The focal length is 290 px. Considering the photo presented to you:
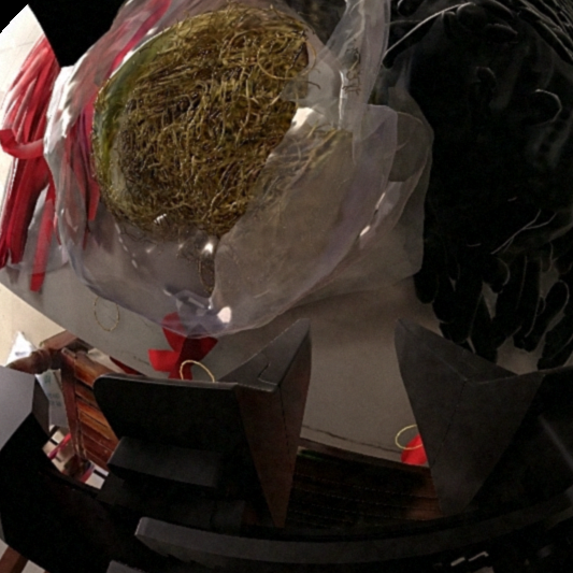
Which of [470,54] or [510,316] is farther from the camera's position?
[510,316]

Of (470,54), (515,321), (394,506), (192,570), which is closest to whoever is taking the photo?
(192,570)

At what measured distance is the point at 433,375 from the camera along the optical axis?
7.0cm

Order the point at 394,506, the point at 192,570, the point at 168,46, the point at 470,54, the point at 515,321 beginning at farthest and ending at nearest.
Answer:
1. the point at 394,506
2. the point at 515,321
3. the point at 168,46
4. the point at 470,54
5. the point at 192,570

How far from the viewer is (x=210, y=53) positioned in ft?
0.406

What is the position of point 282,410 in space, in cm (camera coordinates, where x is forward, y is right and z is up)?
(6.2, -0.1, -2.8)

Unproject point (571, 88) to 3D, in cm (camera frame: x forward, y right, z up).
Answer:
(7.3, 14.0, 11.0)

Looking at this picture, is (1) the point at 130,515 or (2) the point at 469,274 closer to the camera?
(1) the point at 130,515

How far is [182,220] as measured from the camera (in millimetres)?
179

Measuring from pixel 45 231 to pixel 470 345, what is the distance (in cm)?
37.0

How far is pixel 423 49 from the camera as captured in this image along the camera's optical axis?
10.3 cm

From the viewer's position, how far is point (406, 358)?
90mm

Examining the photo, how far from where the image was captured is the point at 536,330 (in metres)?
0.165

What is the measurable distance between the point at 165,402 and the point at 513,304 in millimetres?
221

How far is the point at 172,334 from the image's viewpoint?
0.660ft

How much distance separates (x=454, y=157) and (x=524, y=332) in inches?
5.61

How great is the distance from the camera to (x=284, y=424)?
0.064 m

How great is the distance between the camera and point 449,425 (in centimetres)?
6.0

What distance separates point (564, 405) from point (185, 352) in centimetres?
19.8

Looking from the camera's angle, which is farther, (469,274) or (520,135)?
(469,274)

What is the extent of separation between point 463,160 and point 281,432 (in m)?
0.150

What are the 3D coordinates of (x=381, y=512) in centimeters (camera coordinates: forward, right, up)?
(50.5, 20.1, -51.9)

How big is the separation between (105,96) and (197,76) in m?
0.080
